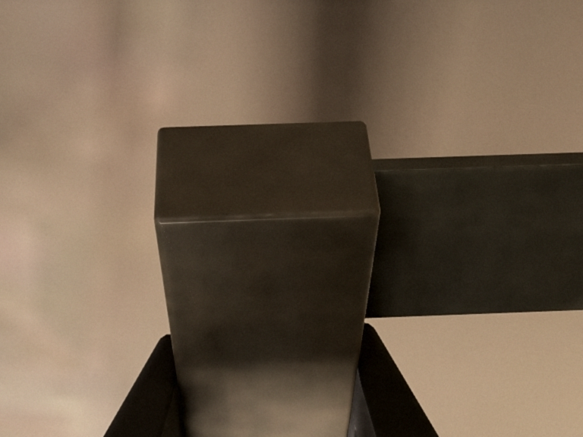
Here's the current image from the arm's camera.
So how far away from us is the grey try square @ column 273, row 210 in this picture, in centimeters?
10 cm
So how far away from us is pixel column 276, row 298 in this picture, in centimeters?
11 cm
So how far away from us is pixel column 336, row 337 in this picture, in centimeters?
12 cm
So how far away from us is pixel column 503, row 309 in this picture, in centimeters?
12 cm
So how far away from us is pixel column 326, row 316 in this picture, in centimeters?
11 cm
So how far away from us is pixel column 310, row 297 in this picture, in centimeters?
11 cm
